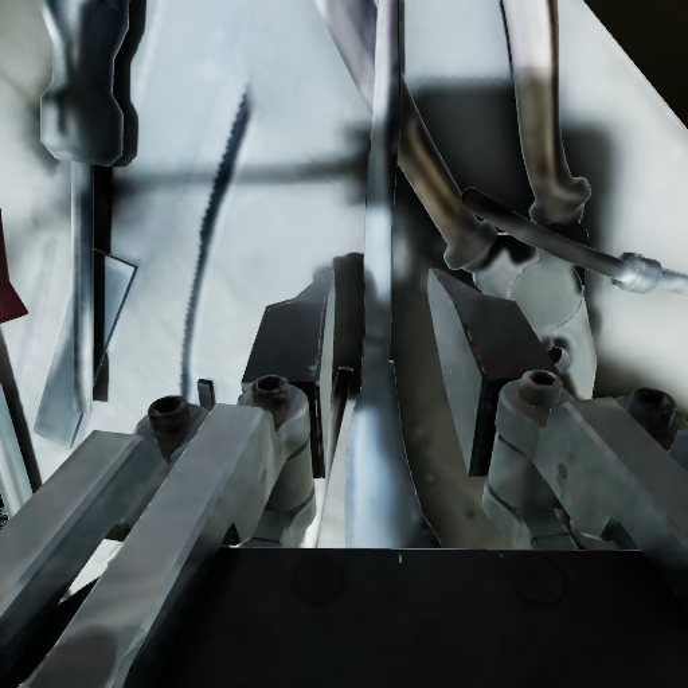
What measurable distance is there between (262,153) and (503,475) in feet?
0.400

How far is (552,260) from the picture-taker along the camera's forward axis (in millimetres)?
148

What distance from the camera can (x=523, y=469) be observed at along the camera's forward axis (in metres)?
0.069

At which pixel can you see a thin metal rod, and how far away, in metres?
[485,207], 0.137 metres

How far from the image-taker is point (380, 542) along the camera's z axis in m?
0.183

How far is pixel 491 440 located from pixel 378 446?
92mm

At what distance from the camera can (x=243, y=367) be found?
17.2 centimetres

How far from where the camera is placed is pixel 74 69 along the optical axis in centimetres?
13.3

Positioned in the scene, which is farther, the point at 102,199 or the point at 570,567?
the point at 102,199

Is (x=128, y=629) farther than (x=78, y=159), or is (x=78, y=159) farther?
(x=78, y=159)

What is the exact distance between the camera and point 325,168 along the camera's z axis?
0.155 metres

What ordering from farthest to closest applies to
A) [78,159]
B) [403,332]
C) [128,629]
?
[403,332]
[78,159]
[128,629]

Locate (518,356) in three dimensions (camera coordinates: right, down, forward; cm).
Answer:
(2.8, 0.2, 8.0)

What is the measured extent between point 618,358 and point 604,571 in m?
0.140

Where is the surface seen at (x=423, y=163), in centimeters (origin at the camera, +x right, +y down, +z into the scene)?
(2.2, -5.1, 14.1)

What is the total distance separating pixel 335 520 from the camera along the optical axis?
0.186 m

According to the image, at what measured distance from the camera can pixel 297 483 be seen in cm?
7.2

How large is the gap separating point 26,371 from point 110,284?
1.84 inches
